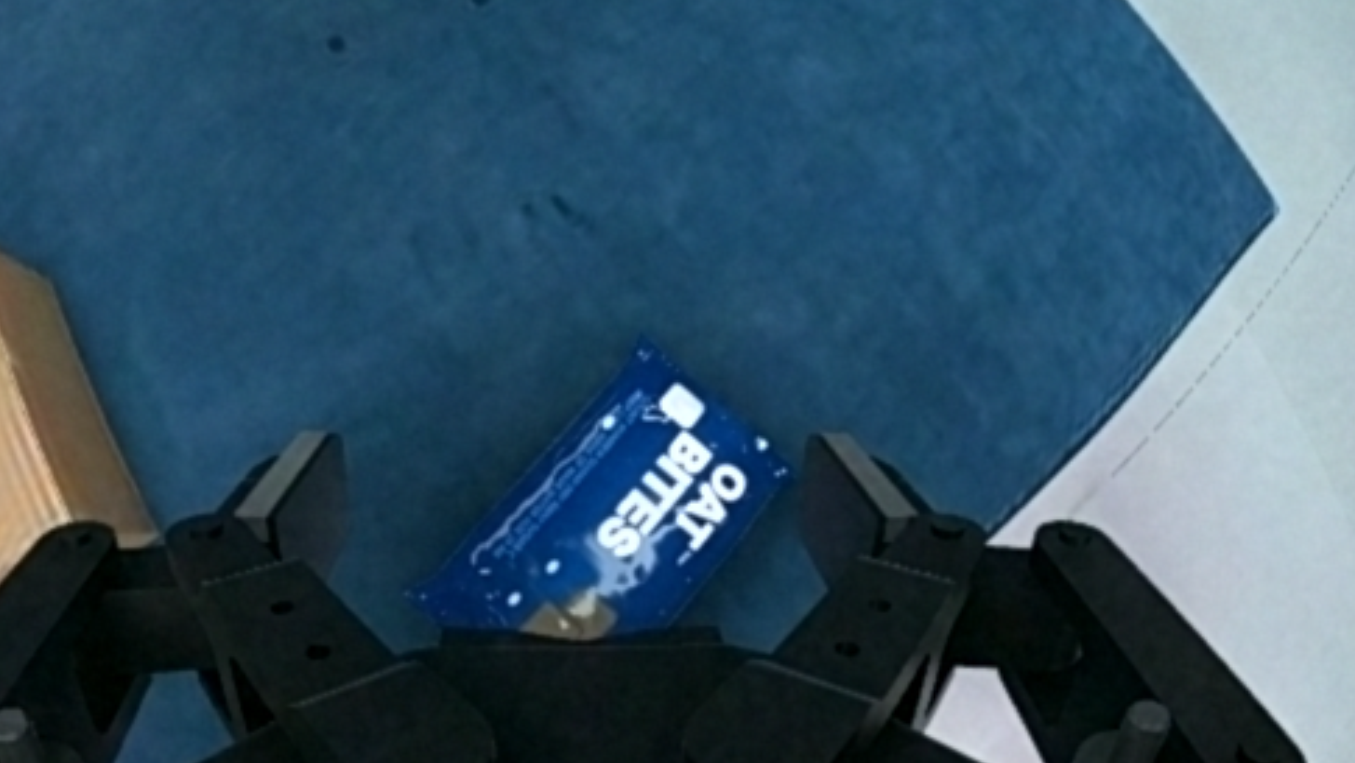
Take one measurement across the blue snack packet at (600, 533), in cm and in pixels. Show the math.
Physical span ≈ 6.3 cm
Endpoints: (530, 469), (683, 609)
Span in pixels = √((683 - 530)² + (609 - 469)²) = 207 px
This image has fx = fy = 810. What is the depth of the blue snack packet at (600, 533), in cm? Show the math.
Distance from the camera = focal length × physical span / span in pixels = 810 × 6.3 / 207 = 24.7 cm
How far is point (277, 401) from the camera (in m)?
0.263
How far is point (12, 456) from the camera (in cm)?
19.7
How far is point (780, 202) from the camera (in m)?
0.291
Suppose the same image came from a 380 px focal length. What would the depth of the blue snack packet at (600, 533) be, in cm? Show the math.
Distance from the camera = focal length × physical span / span in pixels = 380 × 6.3 / 207 = 11.6 cm
